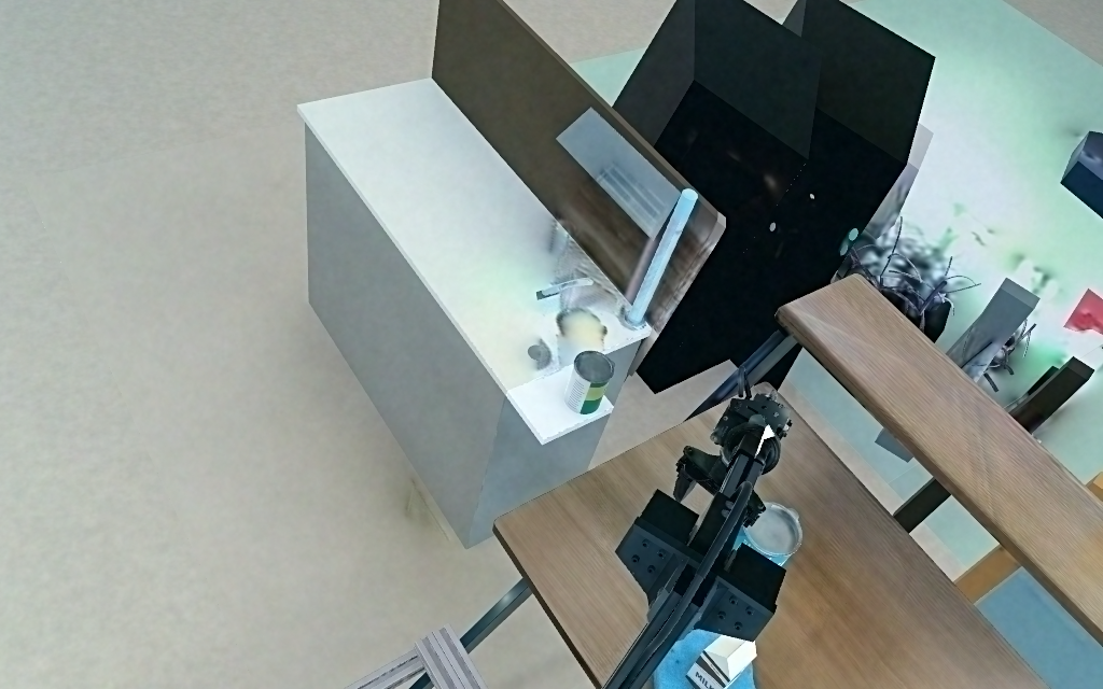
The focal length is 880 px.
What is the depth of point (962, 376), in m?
1.134
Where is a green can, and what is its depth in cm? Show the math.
Pixel: (582, 380)
Edge pixels: (574, 411), (600, 352)
Size in the image = √((600 - 574)² + (411 - 352)²) = 64 px
Actual size ≈ 9.9 cm
Depth = focal length × actual size / size in the image = 880 × 9.9 / 64 = 136.1 cm
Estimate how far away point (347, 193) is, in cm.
162.0
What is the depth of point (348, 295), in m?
1.810
